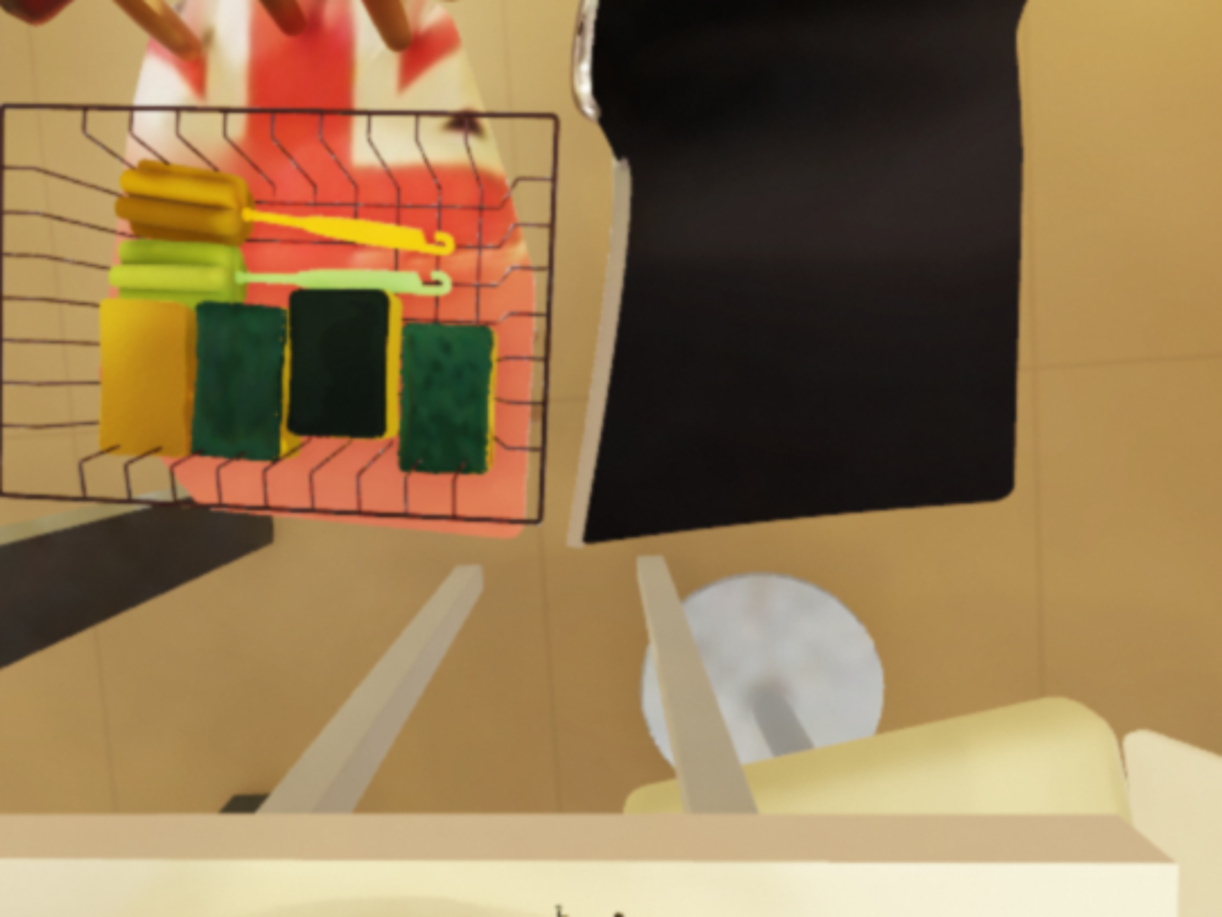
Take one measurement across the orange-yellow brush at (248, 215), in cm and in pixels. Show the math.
Real size ≈ 23.6 cm
Edges: (122, 194), (453, 250)
Size in pixels = sqrt((453 - 122)^2 + (250 - 194)^2) = 336 px
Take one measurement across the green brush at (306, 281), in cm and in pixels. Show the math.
Real size ≈ 23.5 cm
Edges: (108, 272), (449, 289)
Size in pixels = sqrt((449 - 108)^2 + (289 - 272)^2) = 341 px
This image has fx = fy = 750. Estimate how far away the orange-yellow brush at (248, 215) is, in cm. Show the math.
Depth = focal length * real size / size in pixels = 750 * 23.6 / 336 = 52.7 cm
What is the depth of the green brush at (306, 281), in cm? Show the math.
Depth = focal length * real size / size in pixels = 750 * 23.5 / 341 = 51.7 cm
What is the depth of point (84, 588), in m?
0.814
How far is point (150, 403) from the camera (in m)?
0.538
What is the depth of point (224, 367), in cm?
53.1
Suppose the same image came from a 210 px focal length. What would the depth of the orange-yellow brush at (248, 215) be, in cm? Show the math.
Depth = focal length * real size / size in pixels = 210 * 23.6 / 336 = 14.8 cm
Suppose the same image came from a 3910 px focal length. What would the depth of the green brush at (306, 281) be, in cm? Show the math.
Depth = focal length * real size / size in pixels = 3910 * 23.5 / 341 = 269.5 cm
